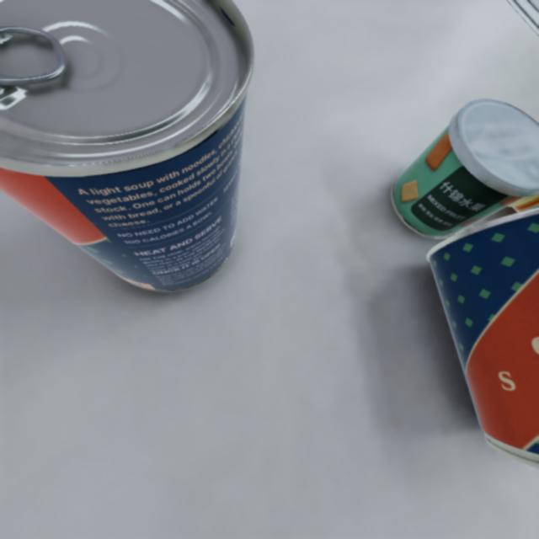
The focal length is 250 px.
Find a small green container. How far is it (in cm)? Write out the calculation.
Location: (459, 198)
Edges: (413, 161), (476, 222)
Apparent size = sqrt((476 - 413)^2 + (222 - 161)^2) = 88 px
Real size: about 6.0 cm
Distance = focal length * real size / apparent size = 250 * 6.0 / 88 = 17.0 cm
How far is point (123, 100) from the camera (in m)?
0.07
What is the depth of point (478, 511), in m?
0.14
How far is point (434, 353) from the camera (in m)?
0.17
